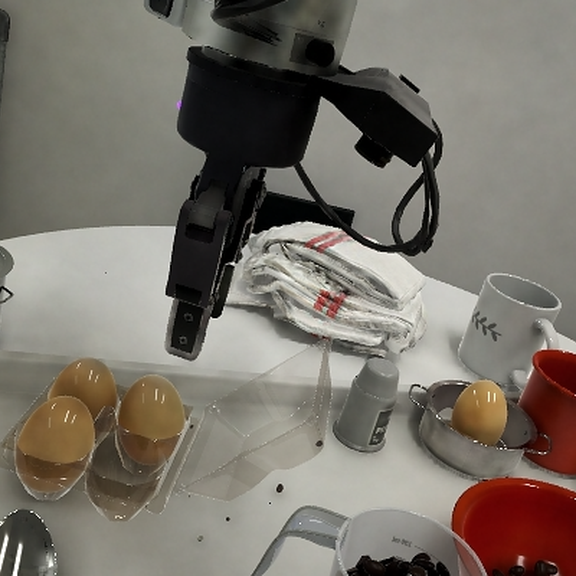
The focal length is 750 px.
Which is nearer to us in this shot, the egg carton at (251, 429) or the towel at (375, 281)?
Looks like the egg carton.
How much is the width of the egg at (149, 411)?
Just about 41 mm.
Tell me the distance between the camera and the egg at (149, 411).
Around 492 mm.
